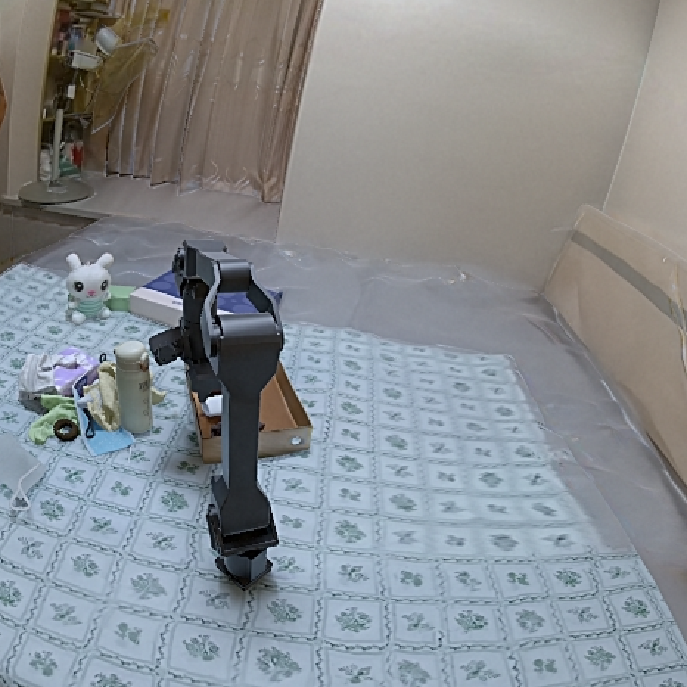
Check whether the distance from the camera to the cream bottle at x=134, y=395 exceeds 60 cm. Answer in JSON.
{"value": true}
How far back is the blue surgical mask at x=105, y=440 relative to the surface at x=70, y=528, as seen by the camera? Report lengths in cm. Answer in JSON.
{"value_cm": 18.9}
From this vantage point, how far off is the light grey pouch at x=19, y=463? Report lengths in cm. Answer in JSON.
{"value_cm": 70.8}
Which has the larger depth value, the green cloth at x=56, y=407 or the white plush rabbit at x=90, y=294? Answer in JSON.
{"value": "white plush rabbit"}
is the surface at x=417, y=369 further away than 50 cm from cam
Answer in JSON.
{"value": true}
the camera and the white crumpled cloth at x=36, y=369 less than 40 cm apart? Answer in JSON.
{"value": false}
